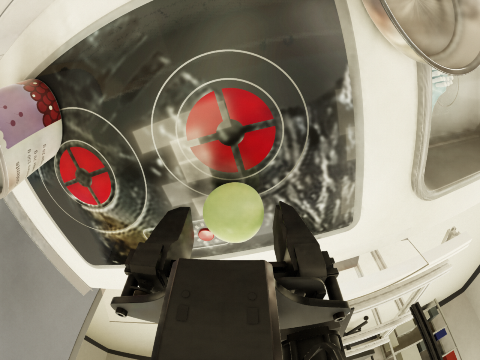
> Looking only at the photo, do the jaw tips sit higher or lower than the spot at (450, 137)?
Lower
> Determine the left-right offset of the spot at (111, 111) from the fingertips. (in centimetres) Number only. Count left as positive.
7.3
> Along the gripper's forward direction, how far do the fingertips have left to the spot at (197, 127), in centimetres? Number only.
1.7
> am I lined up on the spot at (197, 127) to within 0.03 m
No
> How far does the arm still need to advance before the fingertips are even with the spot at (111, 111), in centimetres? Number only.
1.6
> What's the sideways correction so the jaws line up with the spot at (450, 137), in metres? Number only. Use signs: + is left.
-0.278
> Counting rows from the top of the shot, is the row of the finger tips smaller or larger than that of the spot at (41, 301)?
Smaller
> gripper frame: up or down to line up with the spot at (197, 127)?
up
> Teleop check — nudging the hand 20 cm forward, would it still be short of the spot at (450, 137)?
No
